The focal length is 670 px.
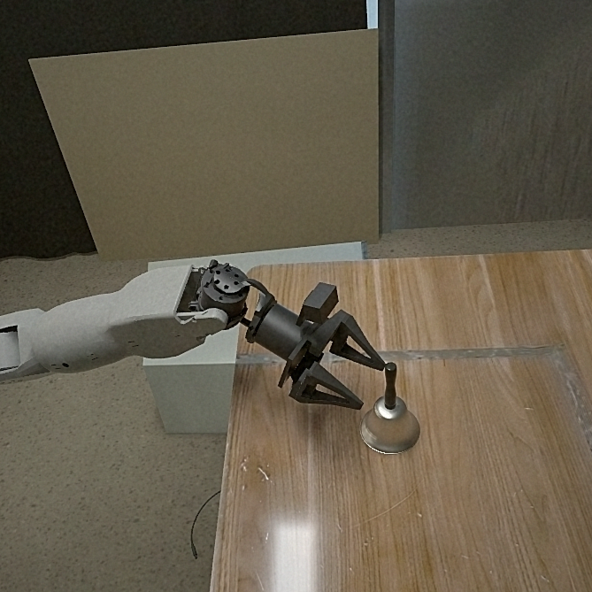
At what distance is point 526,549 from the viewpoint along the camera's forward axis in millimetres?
749

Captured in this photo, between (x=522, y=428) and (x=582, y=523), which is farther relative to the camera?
(x=522, y=428)

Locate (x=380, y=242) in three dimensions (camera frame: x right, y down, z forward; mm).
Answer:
(320, -206, 2542)

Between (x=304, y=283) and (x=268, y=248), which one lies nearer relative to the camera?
(x=304, y=283)

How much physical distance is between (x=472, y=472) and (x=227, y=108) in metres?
1.624

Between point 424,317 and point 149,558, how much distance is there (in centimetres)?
108.4

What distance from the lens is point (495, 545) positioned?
75.5 cm

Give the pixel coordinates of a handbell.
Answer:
(391,421)

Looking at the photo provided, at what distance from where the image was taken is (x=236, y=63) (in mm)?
2047

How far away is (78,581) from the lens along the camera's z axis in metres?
1.665

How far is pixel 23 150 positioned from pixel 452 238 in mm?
1582

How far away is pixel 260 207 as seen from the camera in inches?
95.25

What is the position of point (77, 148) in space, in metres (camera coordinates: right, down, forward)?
(-0.747, -0.505, 2.252)

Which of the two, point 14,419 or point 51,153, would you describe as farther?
point 51,153

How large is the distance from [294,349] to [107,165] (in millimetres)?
1725

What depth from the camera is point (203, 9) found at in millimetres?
1963

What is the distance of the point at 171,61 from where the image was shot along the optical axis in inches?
80.44

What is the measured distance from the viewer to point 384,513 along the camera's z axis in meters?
0.793
